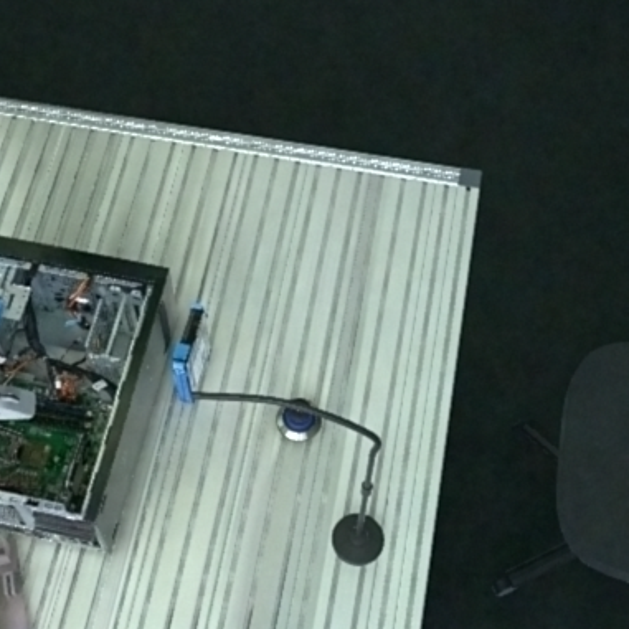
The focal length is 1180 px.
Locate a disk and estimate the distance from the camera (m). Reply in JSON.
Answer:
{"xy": [192, 360], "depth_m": 1.898}

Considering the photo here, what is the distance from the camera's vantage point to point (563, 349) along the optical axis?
2.943 m

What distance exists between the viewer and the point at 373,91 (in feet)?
10.788

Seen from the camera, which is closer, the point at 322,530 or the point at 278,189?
the point at 322,530

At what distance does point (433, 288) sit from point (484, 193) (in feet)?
3.554

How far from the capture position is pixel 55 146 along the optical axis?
7.318ft

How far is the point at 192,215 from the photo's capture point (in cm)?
216.6

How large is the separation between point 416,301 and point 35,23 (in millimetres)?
1822

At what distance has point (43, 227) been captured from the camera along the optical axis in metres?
2.150

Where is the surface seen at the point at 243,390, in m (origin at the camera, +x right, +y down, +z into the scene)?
(-0.121, 0.128, 2.012)

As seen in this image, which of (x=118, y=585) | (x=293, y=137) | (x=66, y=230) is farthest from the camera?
(x=293, y=137)

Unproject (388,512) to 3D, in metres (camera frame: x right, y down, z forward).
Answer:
(0.119, 0.317, 1.922)

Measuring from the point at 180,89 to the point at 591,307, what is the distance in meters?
1.263

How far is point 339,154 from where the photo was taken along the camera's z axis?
2231 millimetres

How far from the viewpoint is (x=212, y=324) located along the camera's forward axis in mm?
2067

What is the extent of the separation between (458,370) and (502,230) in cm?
42.2

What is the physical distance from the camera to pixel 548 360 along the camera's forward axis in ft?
9.608
